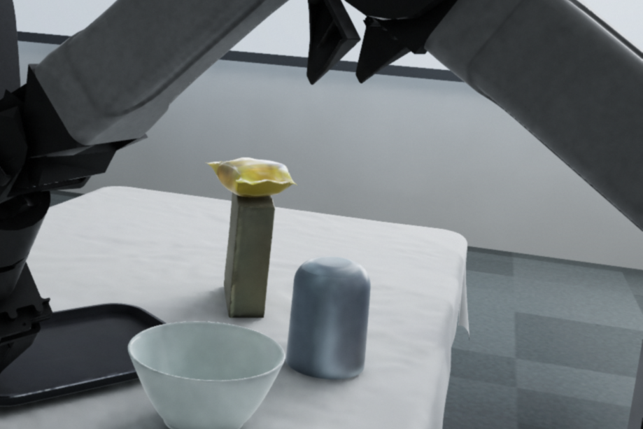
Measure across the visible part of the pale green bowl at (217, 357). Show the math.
True size: about 9.7 cm
Edge pixels: (140, 379), (274, 379)
Apparent size = 274 - 140 = 134 px
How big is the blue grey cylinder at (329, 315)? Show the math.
True size: about 10.8 cm
Edge pixels: (323, 378), (335, 256)
Apparent size = sqrt((335 - 323)^2 + (378 - 256)^2) = 123 px
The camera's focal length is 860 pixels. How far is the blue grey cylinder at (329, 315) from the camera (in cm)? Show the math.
Distance from the camera = focal length * true size / apparent size = 860 * 10.8 / 123 = 75.5 cm
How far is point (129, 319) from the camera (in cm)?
84.6
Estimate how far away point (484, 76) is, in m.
0.37
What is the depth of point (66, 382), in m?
0.70
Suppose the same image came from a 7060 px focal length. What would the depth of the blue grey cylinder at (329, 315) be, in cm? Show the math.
Distance from the camera = focal length * true size / apparent size = 7060 * 10.8 / 123 = 619.9 cm
